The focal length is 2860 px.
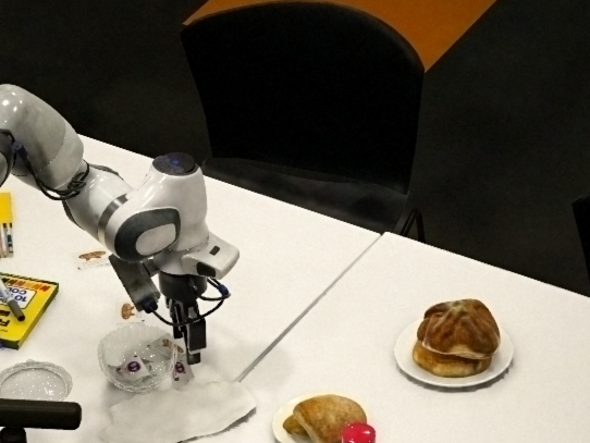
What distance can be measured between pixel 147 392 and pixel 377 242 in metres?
0.538

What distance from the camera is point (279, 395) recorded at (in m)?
4.444

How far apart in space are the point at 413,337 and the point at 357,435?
16.36 inches

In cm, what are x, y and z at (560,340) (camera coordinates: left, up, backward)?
(-42.0, -18.8, -454.2)

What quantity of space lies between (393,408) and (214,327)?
35.6cm

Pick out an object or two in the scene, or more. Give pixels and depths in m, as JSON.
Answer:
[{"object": "glass bowl", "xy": [142, 335], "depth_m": 4.516}, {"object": "large brown bread", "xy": [457, 335], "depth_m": 4.423}, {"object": "white paper napkin", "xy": [204, 408], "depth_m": 4.413}, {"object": "yellow marker box", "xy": [31, 292], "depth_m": 4.654}]

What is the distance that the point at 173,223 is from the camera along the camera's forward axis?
4.267 m

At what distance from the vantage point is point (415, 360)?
4476 mm

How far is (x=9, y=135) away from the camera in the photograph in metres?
4.003

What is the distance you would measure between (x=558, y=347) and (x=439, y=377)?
8.22 inches

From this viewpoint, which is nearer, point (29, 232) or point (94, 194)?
point (94, 194)

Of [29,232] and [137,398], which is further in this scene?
[29,232]

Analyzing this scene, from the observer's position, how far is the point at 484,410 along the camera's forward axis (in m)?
4.400

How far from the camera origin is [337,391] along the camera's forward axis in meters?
4.449

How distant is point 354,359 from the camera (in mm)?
4514

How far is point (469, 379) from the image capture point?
14.595ft

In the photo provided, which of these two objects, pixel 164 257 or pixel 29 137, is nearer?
pixel 29 137

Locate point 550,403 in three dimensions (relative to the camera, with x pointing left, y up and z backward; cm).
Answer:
(-39.3, -28.0, -441.1)
